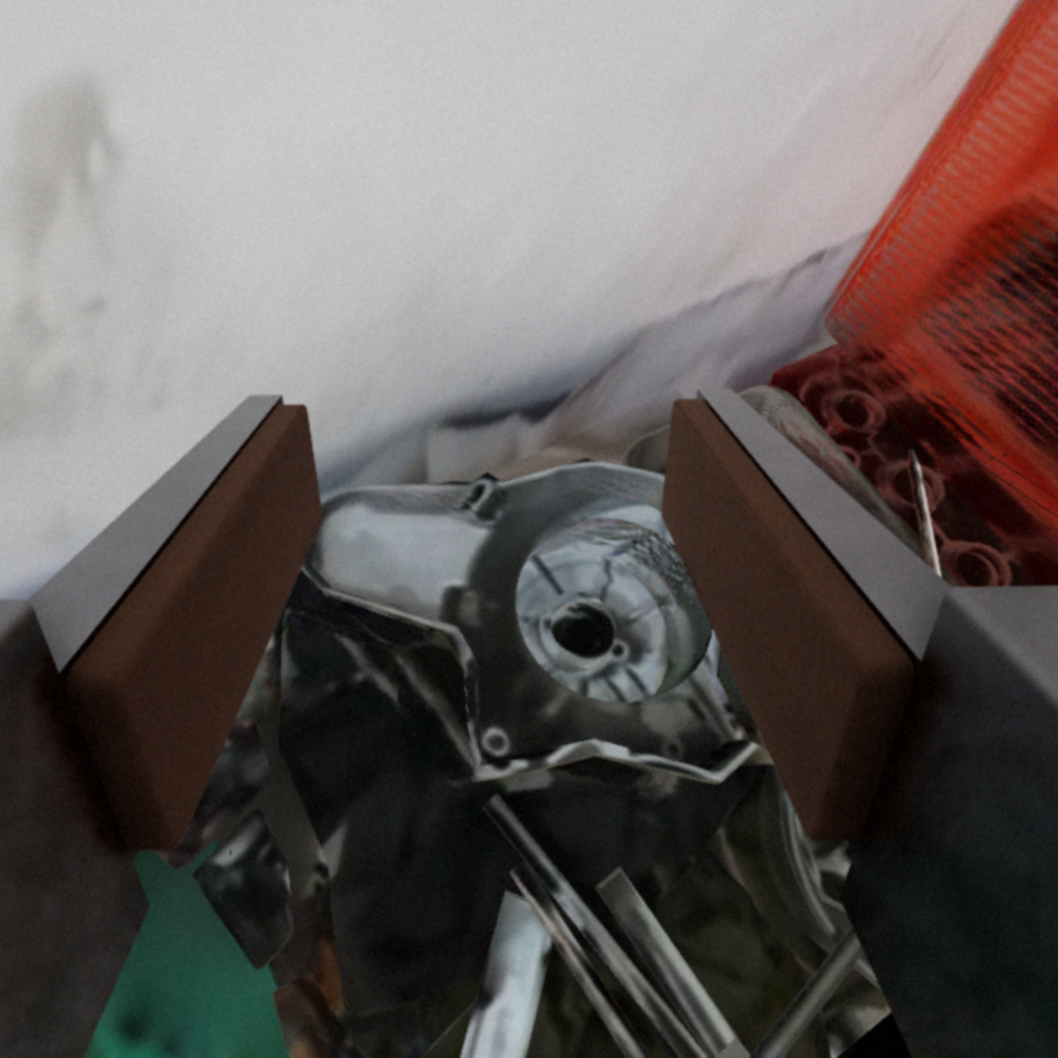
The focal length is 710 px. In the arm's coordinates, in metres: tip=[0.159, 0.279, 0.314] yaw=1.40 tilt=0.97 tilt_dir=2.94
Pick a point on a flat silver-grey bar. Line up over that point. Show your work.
Flat silver-grey bar: pixel (624, 896)
Where the gripper would land: (467, 767)
Offset right in the image: about 0.069 m
Offset up in the image: about -0.053 m
Image right, in the arm's axes = (cos(yaw), sin(yaw)) = (cos(1.40), sin(1.40)) = (0.170, 0.985)
Image up, in the arm's axes = (-sin(yaw), cos(yaw)) = (-0.985, 0.170)
Move = offset right * image right + offset up * image up = 0.069 * (0.170, 0.985) + (-0.053) * (-0.985, 0.170) = (0.064, 0.059) m
New position = tip + move = (0.159, 0.279) + (0.064, 0.059) = (0.223, 0.338) m
Distance to move = sqrt(0.064^2 + 0.059^2) = 0.087 m
Lined up already (within 0.02 m)? 0.087 >= 0.02, so no
